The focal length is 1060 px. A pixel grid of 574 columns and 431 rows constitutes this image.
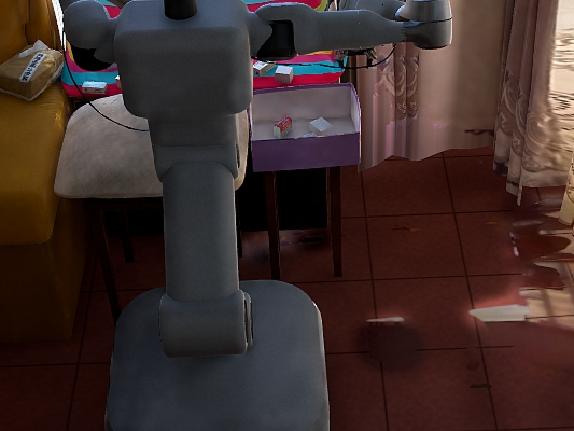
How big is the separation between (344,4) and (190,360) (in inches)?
39.43

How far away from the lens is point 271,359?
2781mm

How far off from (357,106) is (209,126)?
2.374 feet

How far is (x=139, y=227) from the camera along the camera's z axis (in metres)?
3.540

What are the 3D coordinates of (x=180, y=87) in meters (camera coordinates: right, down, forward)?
(-0.237, -0.284, 2.361)

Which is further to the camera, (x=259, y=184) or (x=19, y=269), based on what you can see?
(x=259, y=184)

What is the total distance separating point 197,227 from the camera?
8.148 ft

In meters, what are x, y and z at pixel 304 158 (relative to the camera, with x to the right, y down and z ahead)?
(0.049, -0.160, 2.997)

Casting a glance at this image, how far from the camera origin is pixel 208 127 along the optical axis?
2467 mm

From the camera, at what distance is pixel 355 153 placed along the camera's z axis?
9.851 ft

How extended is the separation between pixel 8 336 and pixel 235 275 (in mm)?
1036

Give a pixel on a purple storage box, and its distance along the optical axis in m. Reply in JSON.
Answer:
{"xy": [269, 149], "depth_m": 2.964}

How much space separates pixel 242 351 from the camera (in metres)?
2.476

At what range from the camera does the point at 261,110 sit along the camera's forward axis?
3168mm

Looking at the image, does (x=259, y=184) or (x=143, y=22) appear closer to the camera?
(x=143, y=22)

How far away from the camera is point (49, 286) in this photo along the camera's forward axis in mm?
3057

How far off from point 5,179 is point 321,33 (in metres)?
1.018
